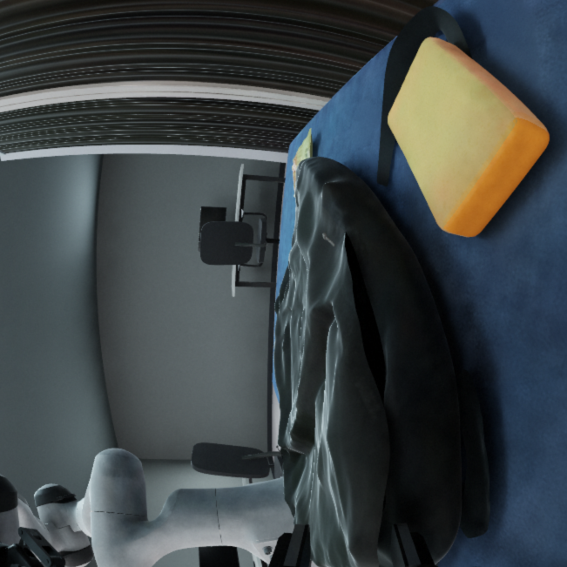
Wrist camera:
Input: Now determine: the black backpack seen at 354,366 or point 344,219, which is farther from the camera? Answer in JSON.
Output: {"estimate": "point 344,219"}
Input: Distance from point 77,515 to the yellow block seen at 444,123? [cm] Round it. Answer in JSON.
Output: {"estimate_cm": 90}
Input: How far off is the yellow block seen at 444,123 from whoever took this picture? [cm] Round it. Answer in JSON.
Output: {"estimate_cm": 14}
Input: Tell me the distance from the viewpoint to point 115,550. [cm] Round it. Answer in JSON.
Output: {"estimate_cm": 40}
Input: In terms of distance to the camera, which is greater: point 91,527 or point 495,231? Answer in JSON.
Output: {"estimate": "point 91,527"}
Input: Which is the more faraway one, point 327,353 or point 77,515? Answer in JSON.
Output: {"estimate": "point 77,515"}
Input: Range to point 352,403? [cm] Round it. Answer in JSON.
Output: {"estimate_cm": 15}
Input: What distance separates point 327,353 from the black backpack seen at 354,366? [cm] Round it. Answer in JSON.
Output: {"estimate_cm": 4}
